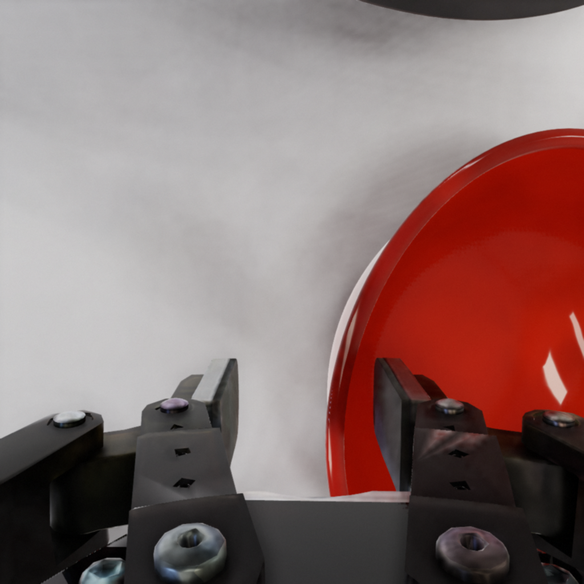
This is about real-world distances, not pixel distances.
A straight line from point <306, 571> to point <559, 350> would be 0.201 meters long.
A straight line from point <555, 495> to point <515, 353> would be 0.142 meters long.
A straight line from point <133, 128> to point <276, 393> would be 0.099 meters long.
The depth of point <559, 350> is 0.231 meters.
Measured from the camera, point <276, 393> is 0.195 meters away.
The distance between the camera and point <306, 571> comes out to 0.062 meters.
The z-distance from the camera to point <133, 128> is 0.163 meters.
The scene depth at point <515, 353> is 0.230 meters.
